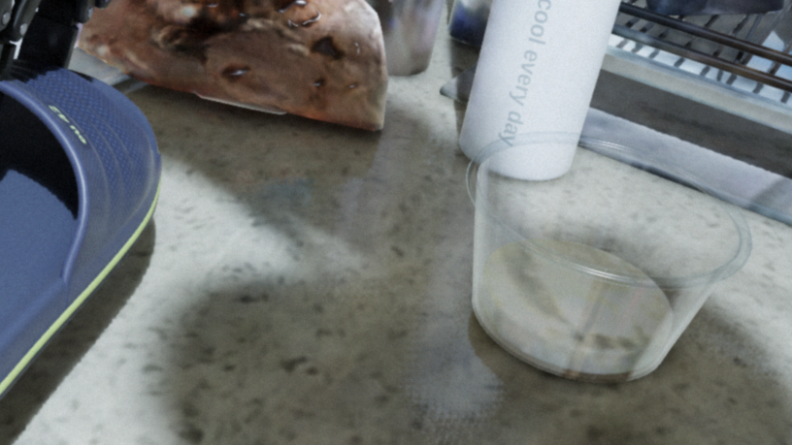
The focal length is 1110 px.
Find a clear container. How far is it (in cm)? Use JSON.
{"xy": [575, 249], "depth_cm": 58.9}
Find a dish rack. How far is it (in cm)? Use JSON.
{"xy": [676, 22], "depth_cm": 68.6}
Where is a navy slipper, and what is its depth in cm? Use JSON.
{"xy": [13, 206], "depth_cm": 46.5}
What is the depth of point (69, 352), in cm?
49.0
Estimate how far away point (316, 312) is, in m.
0.54
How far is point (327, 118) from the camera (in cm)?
70.3
